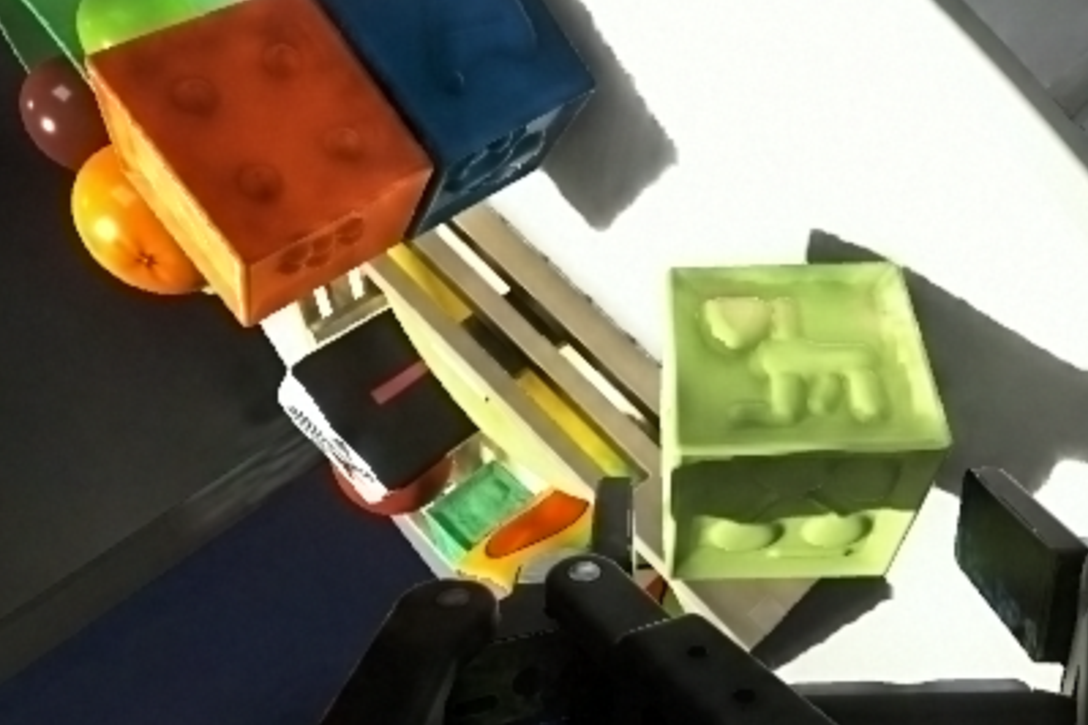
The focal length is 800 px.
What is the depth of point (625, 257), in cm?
26.2
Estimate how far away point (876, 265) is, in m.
0.182
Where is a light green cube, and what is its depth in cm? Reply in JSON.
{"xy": [846, 377], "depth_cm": 16.4}
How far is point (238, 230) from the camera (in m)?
0.178
